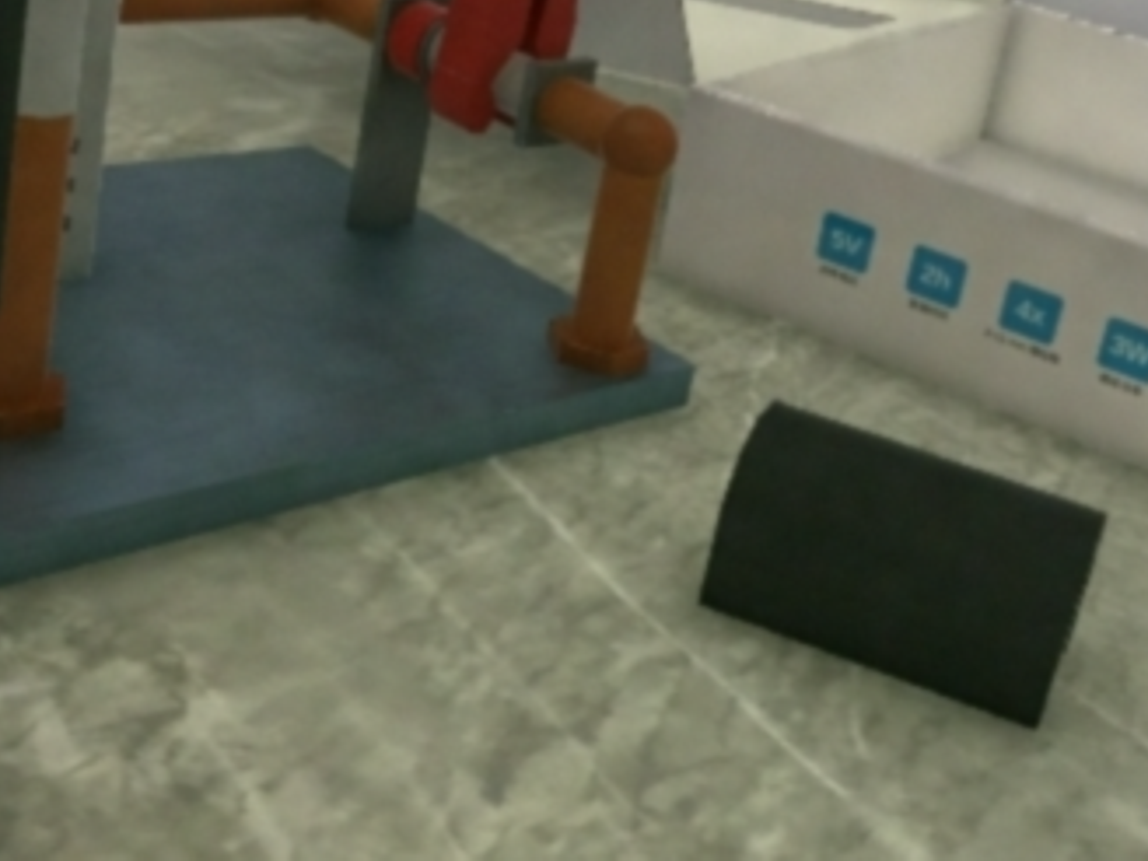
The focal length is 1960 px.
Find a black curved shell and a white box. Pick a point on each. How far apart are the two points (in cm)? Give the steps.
Black curved shell: pixel (915, 544), depth ≈ 40.5 cm
White box: pixel (1146, 299), depth ≈ 52.8 cm
Gap across the image ≈ 9.0 cm
Depth gap = 52.8 − 40.5 = 12.3 cm
Total distance = √(gap across the image² + depth gap²) = √(9.0² + 12.3²) = 15.2 cm
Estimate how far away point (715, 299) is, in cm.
59.7
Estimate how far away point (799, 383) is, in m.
0.55
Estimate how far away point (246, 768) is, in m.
0.34
